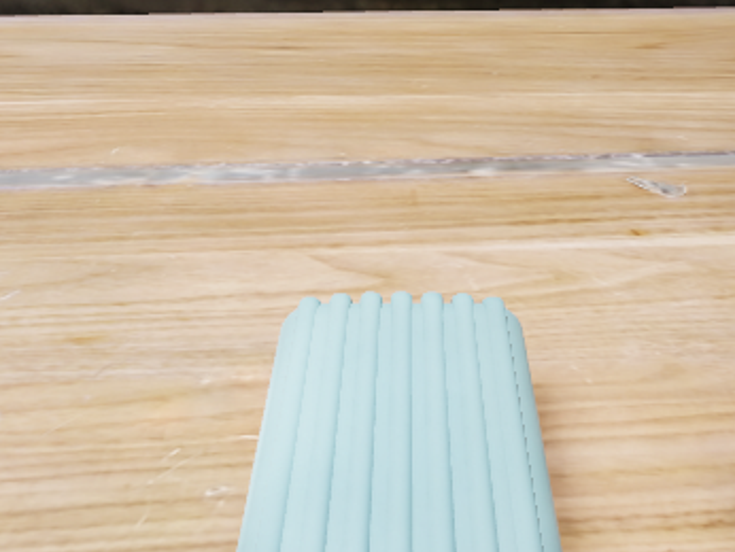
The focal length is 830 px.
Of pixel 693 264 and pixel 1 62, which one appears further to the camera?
pixel 1 62

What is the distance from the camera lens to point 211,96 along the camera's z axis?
517 mm

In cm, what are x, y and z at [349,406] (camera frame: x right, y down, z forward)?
(-0.4, 3.5, 21.4)

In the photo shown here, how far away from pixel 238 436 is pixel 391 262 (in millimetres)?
116

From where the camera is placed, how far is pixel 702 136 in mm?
454

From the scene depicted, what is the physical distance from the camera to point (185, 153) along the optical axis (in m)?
0.451

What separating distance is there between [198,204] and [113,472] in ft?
0.566

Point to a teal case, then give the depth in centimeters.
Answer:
(362, 442), 20.1 centimeters

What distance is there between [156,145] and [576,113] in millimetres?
238

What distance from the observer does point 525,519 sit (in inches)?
7.09

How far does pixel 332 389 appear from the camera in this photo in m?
0.219

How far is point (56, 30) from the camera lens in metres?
0.626

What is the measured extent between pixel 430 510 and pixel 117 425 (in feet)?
0.444

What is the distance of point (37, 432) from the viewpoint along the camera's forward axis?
0.276 meters

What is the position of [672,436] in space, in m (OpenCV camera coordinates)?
(0.101, 0.053, 0.263)

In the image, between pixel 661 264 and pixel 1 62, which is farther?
pixel 1 62

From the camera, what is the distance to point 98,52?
58.7cm
